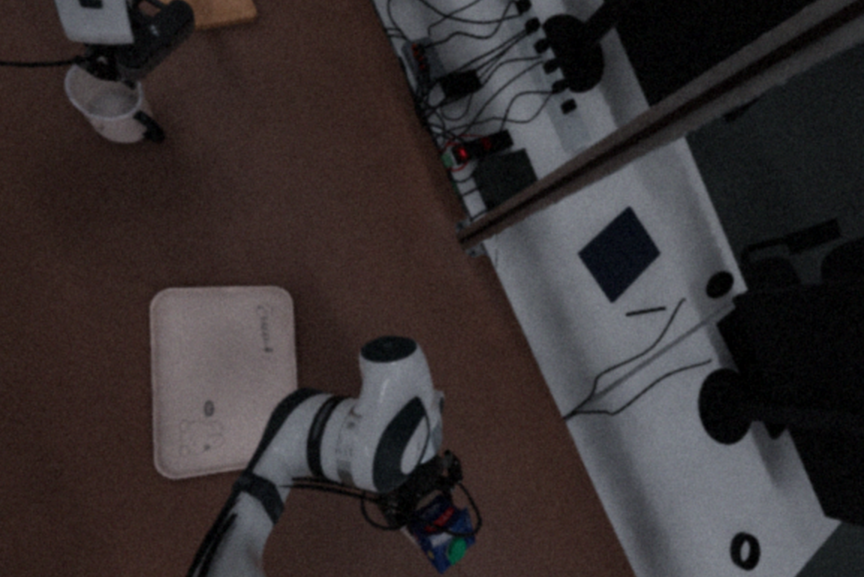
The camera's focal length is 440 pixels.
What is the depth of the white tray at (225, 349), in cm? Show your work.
Real size ≈ 31.0 cm
Edges: (222, 286), (226, 470)
Size in the image = √((226 − 222)² + (470 − 286)²) = 184 px
Distance from the camera = focal length × real size / size in the image = 440 × 31.0 / 184 = 74.1 cm
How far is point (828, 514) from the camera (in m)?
1.071
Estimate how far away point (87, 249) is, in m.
0.703
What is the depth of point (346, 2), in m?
0.899
